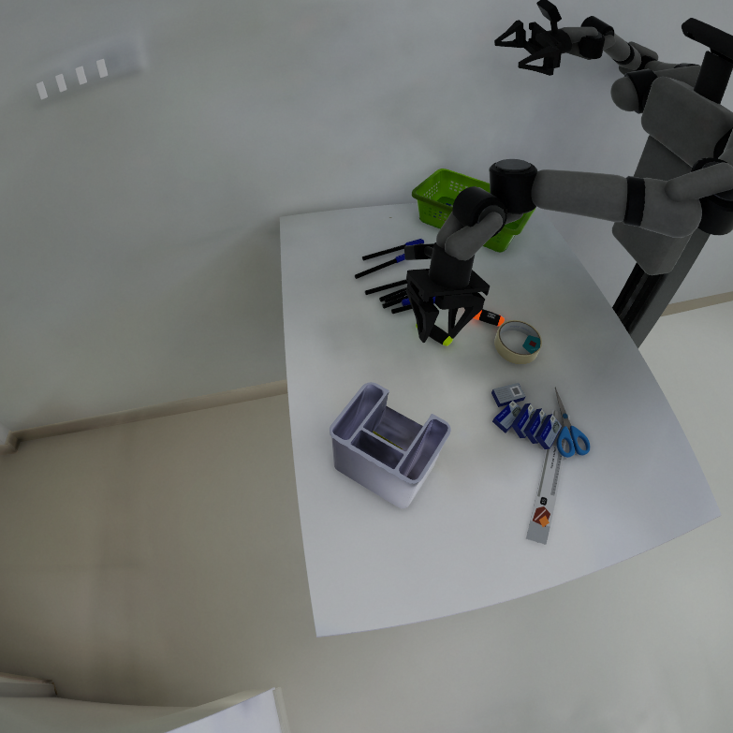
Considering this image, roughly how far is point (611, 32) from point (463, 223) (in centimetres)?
67.2

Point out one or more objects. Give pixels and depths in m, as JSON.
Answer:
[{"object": "gray organizer", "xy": [373, 440], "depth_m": 0.559}, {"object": "tape roll", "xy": [520, 338], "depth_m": 0.746}, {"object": "ruler", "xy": [538, 521], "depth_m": 0.570}]

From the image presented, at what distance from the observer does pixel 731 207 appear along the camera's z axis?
1.193 ft

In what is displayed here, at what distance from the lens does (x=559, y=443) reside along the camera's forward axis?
63.6cm

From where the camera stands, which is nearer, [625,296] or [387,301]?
[387,301]

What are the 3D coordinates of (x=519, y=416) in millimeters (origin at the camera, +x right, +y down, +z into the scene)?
(242, 80, 655)

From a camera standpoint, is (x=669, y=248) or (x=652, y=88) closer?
(x=652, y=88)

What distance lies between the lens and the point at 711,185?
363 millimetres

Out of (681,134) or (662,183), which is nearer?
(662,183)

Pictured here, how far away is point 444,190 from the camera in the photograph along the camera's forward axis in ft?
3.434

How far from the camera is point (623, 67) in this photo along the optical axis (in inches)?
30.56

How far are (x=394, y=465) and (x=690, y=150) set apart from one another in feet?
2.481

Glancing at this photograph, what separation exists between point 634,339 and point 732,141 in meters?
0.779

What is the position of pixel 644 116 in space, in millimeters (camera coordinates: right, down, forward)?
(554, -495, 633)

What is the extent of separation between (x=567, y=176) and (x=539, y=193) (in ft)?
0.142

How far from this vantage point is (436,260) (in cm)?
54.3

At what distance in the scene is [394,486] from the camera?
0.551 m

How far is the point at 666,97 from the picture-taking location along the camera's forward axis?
0.560 m
